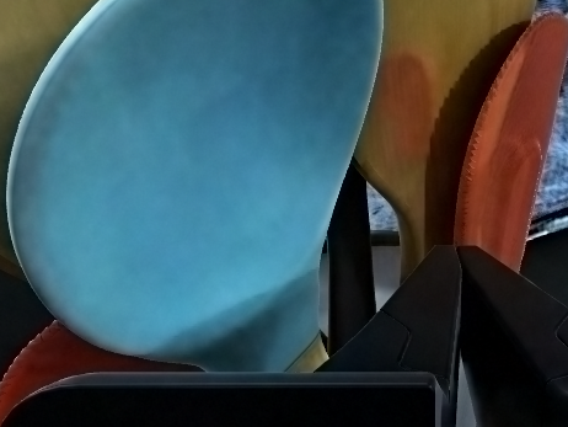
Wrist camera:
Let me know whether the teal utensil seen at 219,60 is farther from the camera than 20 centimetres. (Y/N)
N
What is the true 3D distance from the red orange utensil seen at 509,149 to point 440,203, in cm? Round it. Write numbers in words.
two centimetres
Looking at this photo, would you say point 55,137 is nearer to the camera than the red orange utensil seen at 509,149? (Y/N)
Y
